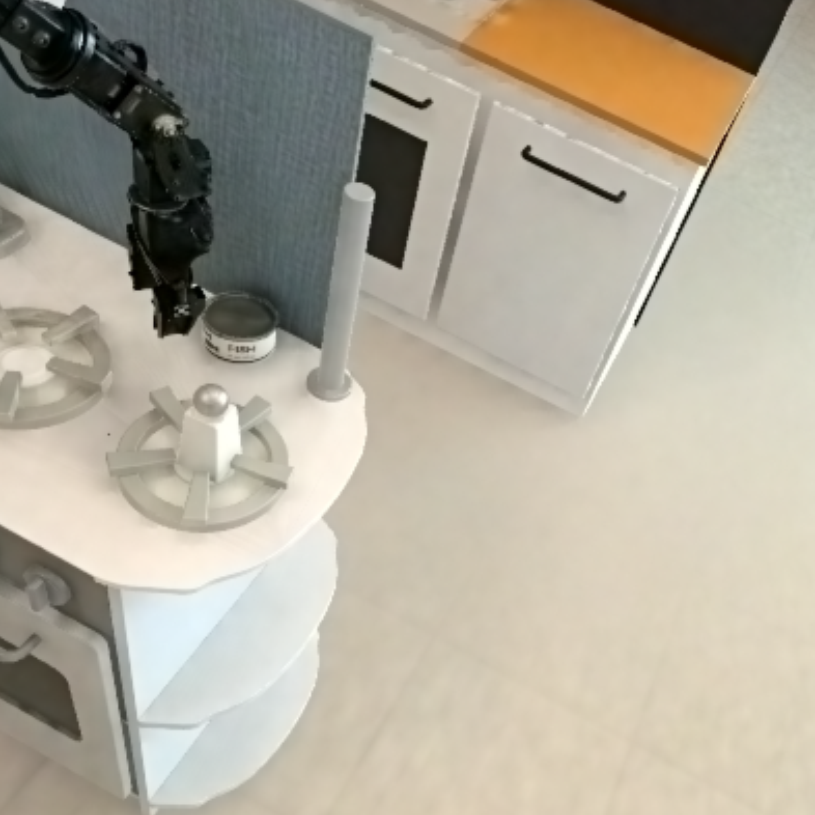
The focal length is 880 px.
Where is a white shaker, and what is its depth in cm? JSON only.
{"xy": [208, 448], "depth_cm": 66.3}
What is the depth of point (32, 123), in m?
0.78
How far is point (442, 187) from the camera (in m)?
1.38
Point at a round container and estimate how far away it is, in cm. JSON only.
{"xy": [229, 341], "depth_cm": 76.0}
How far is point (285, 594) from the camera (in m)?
0.91
